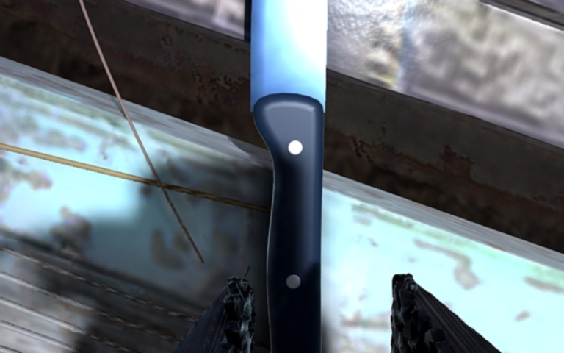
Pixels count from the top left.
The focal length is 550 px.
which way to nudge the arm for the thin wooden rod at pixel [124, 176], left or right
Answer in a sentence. With respect to the fingers, the thin wooden rod at pixel [124, 176] is located on the left.
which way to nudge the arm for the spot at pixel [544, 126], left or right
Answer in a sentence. With respect to the fingers, the spot at pixel [544, 126] is located on the right.
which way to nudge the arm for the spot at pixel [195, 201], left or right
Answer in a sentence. With respect to the fingers, the spot at pixel [195, 201] is located on the left.
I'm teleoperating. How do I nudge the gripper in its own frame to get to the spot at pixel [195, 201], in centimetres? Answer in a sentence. Measured from the fingertips in the tool frame, the spot at pixel [195, 201] lies 3.5cm left, 1.7cm down and 6.5cm forward.
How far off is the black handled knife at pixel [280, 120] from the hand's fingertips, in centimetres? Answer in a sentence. From the fingertips, the distance to the black handled knife at pixel [280, 120] comes to 6.4cm.
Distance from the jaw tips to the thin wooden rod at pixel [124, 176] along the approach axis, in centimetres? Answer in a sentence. The thin wooden rod at pixel [124, 176] lies ahead of the gripper tips, along the gripper axis, by 6.5cm.
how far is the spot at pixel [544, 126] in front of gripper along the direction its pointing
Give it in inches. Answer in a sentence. Ignoring sideways offset, the spot at pixel [544, 126] is ahead of the fingertips along the gripper's axis by 3.2in.
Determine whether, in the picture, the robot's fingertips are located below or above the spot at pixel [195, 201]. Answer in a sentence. In the picture, the robot's fingertips are below the spot at pixel [195, 201].
